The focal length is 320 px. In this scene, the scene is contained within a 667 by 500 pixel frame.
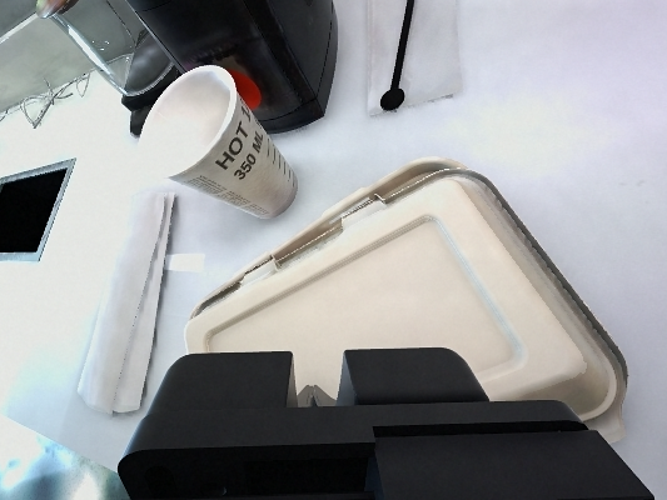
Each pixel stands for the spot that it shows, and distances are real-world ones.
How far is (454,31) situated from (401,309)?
10.42 inches

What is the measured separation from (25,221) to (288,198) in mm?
722

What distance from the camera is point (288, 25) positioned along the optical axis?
0.788ft

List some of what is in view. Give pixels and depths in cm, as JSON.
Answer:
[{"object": "paper cup", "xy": [205, 113], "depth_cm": 25.7}, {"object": "folded paper towels", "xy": [133, 341], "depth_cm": 31.5}, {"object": "black long-handled scoop", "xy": [394, 94], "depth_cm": 28.6}, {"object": "black coffee grinder", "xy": [305, 53], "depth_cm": 26.8}, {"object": "napkin", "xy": [431, 24], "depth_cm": 29.8}]

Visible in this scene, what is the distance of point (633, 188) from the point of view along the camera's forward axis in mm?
205

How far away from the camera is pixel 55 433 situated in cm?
33.6

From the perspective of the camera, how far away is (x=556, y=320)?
5.38 inches

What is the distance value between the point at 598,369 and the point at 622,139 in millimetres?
162

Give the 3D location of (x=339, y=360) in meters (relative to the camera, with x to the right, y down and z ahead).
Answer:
(0.003, 0.058, 0.166)

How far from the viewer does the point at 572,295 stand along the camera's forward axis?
15.9 centimetres

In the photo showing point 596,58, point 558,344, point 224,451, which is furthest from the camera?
point 596,58

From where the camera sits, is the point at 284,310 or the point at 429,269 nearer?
the point at 429,269

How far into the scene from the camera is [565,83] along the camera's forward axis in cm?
23.9

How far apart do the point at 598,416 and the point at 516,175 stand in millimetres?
154

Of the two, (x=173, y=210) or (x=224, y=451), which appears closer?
(x=224, y=451)

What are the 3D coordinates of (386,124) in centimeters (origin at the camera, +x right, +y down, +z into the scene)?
(4.6, -11.3, 28.7)

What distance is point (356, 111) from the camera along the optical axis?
304mm

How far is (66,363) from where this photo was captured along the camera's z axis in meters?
0.36
